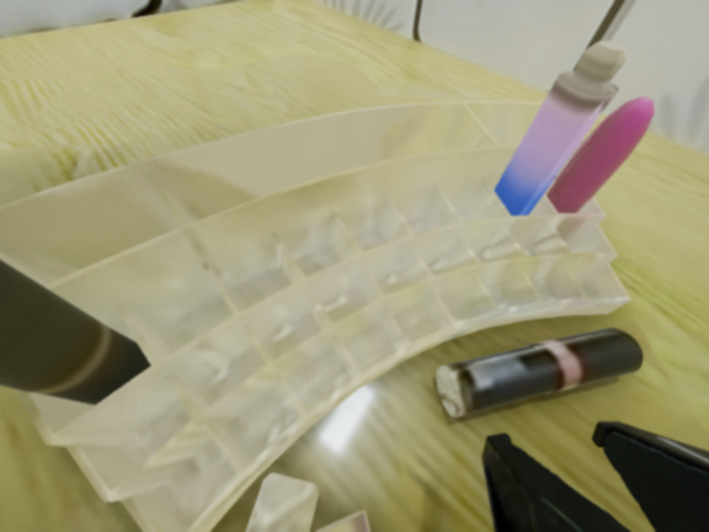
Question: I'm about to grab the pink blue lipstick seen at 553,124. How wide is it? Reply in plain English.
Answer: Probably around 21 millimetres.

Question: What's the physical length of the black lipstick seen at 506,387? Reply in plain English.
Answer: Around 47 millimetres, longest side.

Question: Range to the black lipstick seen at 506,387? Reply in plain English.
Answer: 101 millimetres or so.

